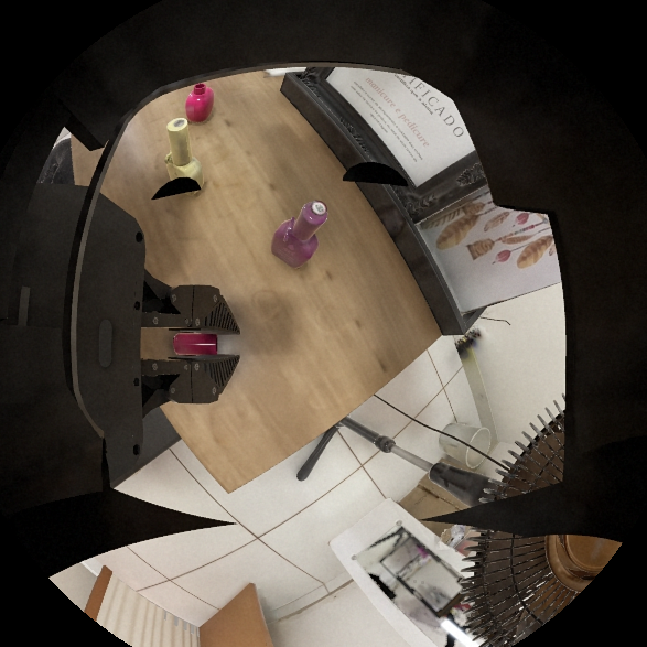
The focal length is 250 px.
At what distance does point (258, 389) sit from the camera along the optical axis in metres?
0.212

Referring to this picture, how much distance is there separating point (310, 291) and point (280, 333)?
48 millimetres

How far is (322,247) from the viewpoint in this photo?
244mm

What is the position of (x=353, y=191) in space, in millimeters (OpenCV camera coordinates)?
(34, -152, 263)

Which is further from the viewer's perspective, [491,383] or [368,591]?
[491,383]

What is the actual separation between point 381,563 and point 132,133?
57.69 inches

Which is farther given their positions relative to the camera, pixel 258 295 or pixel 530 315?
pixel 530 315

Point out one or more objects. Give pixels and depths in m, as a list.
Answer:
- purple polish bottle [297,250]: 0.194 m
- hot pink polish bottle [202,104]: 0.177 m

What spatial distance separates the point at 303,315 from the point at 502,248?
217 mm

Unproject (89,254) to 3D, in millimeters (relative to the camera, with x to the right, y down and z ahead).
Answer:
(-60, -19, 44)

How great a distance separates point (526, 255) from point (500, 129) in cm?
26.6

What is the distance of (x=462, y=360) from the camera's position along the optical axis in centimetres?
132.9

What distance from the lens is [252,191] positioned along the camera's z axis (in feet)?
0.733

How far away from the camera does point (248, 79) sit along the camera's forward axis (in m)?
0.228

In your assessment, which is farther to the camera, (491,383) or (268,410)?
(491,383)

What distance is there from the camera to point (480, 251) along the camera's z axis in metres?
0.230

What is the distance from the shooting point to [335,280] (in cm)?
24.6

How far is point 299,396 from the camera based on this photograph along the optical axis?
0.225 metres
